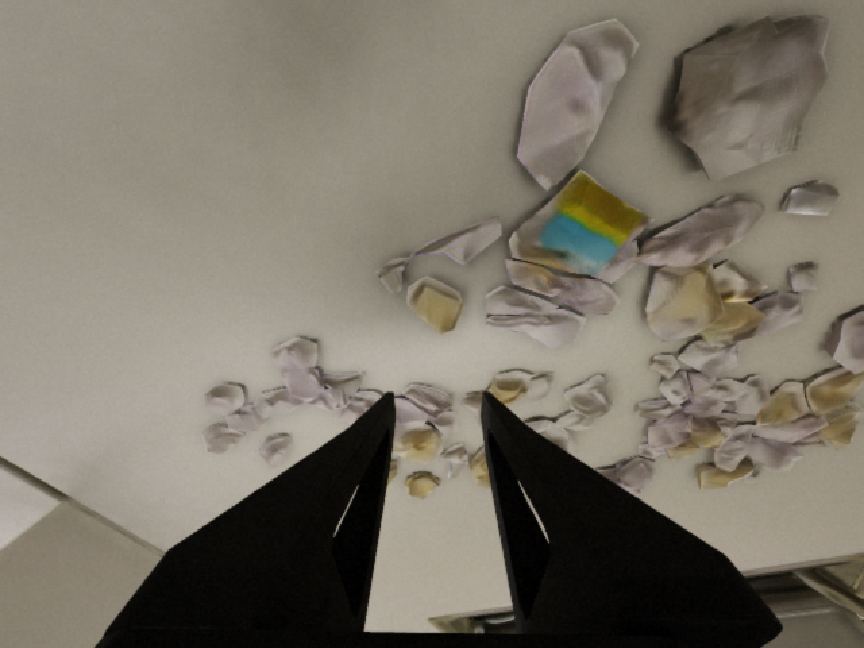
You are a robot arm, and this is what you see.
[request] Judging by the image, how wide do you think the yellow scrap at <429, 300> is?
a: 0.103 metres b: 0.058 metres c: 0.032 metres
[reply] c
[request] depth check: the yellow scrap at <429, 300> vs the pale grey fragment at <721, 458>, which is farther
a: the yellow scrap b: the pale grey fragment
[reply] b
